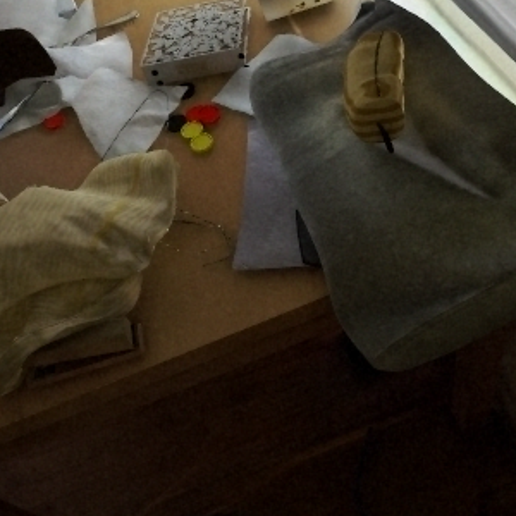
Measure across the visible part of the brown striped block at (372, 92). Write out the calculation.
Real size ≈ 6.1 cm
Edge pixels: (344, 92), (402, 92)
Apparent size = 402 - 344 = 58 px
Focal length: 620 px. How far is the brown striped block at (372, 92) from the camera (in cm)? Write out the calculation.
Distance = focal length · real size / apparent size = 620 · 6.1 / 58 = 65.2 cm
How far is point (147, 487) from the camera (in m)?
1.386
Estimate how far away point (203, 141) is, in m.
0.865
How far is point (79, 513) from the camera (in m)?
1.391
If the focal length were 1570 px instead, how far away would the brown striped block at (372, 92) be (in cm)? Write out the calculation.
Distance = focal length · real size / apparent size = 1570 · 6.1 / 58 = 165.1 cm
